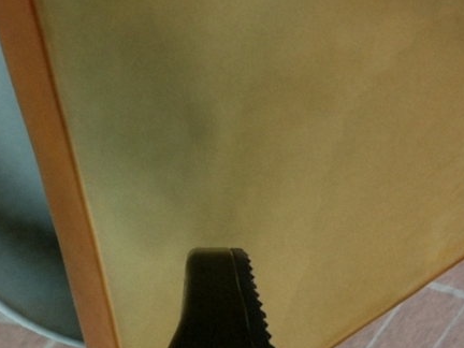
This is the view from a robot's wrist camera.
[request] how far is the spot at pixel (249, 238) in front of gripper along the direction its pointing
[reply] About 2.0 cm.
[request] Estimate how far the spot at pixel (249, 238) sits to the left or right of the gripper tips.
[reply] 1.6 cm left.
